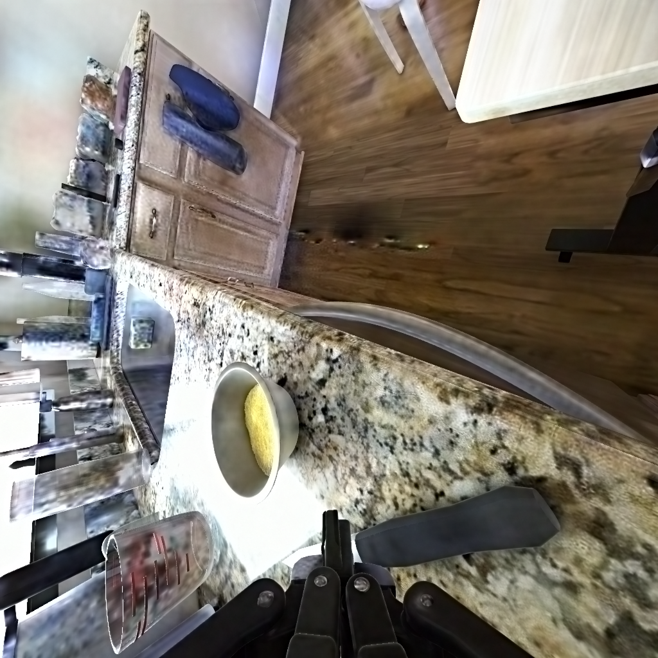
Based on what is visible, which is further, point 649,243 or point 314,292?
point 314,292

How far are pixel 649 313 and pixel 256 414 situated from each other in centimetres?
103.9

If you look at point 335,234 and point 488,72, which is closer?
point 488,72

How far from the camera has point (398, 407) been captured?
199 mm

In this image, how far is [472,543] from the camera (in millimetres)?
147

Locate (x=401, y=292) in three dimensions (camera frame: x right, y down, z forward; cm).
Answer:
(33.2, -16.7, 119.1)

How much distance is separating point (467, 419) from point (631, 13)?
308 millimetres

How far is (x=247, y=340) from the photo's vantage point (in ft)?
1.150

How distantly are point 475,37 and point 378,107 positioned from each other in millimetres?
1366

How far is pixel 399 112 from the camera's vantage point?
1239 mm

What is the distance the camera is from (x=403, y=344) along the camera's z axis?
416 millimetres

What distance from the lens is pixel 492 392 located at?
16.8 cm

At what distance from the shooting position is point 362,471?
21.9 centimetres

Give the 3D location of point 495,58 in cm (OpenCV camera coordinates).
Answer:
(15.4, -25.0, 24.0)

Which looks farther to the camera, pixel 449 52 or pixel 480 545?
pixel 449 52

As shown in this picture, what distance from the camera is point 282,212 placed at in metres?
1.604

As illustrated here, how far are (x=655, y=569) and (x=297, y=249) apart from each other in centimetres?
174.8
